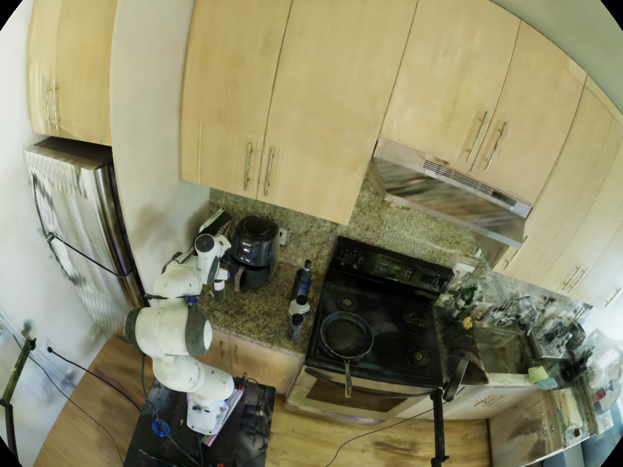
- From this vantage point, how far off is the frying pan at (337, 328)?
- From the viewpoint of this photo, the frying pan at (337, 328) is 1.26m away.
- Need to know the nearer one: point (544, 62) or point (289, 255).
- Weighing point (544, 62) against point (289, 255) for camera distance, the nearer is point (544, 62).
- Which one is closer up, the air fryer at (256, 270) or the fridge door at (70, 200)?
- Between the air fryer at (256, 270) and the fridge door at (70, 200), the lens is nearest to the fridge door.
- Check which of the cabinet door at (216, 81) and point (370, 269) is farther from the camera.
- Of the two, the cabinet door at (216, 81) and point (370, 269), the farther is point (370, 269).
